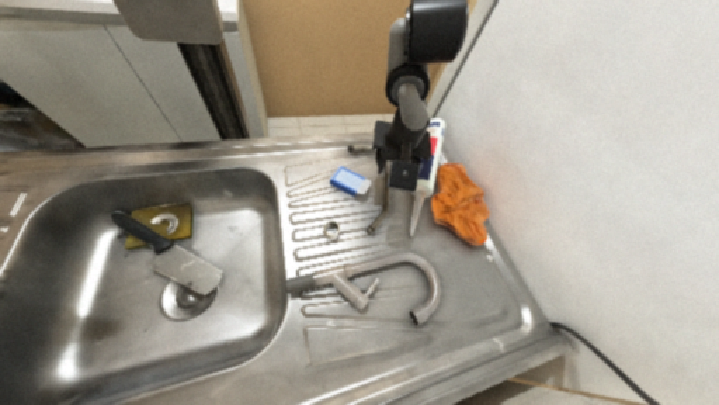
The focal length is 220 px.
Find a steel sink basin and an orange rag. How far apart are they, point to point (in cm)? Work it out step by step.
Steel sink basin: at (113, 315), depth ≈ 38.3 cm
Orange rag: at (458, 207), depth ≈ 45.6 cm
Gap across the image ≈ 65.0 cm
Depth gap = 45.6 − 38.3 = 7.3 cm
Distance = √(gap across the image² + depth gap²) = √(65.0² + 7.3²) = 65.4 cm
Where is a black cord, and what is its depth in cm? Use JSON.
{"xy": [632, 384], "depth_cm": 25.0}
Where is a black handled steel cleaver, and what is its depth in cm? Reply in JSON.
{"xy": [170, 260], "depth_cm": 43.1}
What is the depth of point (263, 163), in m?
0.473
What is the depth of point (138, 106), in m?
0.954
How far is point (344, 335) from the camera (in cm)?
33.3
